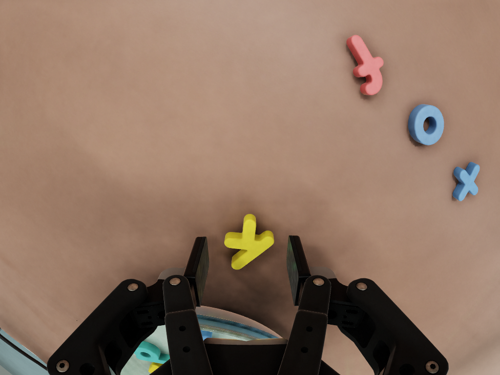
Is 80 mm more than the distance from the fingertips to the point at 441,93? No.
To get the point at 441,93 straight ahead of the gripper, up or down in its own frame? Up.
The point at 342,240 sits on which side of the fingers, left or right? Right.
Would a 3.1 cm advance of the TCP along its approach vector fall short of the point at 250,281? No.
